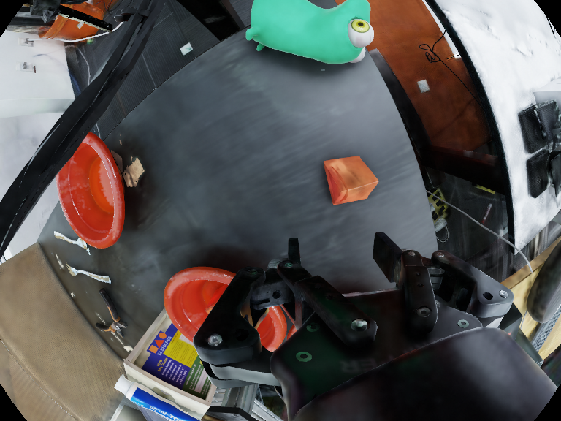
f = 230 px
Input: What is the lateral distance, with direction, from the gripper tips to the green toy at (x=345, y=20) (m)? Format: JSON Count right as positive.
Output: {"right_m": 0.013}
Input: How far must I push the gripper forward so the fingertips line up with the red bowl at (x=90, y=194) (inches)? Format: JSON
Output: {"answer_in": 5.1}
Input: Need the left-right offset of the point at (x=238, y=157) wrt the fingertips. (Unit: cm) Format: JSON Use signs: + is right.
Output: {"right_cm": -9.2}
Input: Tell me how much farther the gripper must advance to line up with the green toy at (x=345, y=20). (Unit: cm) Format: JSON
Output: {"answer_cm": 2.7}
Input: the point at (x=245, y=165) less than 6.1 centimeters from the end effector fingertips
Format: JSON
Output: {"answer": false}
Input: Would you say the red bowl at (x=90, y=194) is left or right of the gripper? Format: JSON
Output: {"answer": "left"}
